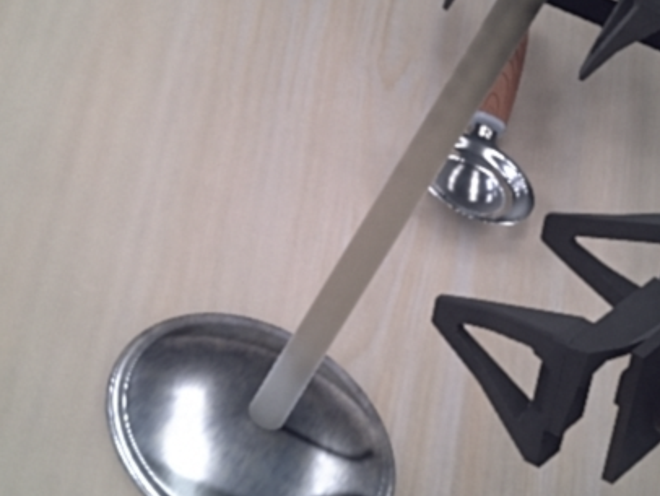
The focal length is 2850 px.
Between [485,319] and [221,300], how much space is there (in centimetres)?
27.3

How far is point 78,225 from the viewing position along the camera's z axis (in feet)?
4.640

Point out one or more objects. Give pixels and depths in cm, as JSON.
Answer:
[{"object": "steel utensil stand", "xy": [212, 452], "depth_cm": 133.0}]

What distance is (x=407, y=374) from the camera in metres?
1.440

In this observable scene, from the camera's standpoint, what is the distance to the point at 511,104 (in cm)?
158.1

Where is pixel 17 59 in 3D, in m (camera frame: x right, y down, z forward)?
(-0.162, -0.098, 1.475)

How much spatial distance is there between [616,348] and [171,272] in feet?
1.116

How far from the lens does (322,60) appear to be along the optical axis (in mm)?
1574

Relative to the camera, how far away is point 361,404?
1405 mm

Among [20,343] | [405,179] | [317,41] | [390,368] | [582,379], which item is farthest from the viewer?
[317,41]

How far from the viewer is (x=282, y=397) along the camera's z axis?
133.3 centimetres

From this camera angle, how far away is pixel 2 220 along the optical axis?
1.395m

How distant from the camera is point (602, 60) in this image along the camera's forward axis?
1.568 metres

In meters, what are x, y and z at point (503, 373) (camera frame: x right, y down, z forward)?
(0.072, 0.052, 1.187)

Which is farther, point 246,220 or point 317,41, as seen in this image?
point 317,41

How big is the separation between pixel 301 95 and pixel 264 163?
0.212 feet

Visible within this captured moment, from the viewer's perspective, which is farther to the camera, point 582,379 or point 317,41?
point 317,41

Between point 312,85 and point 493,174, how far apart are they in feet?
0.366
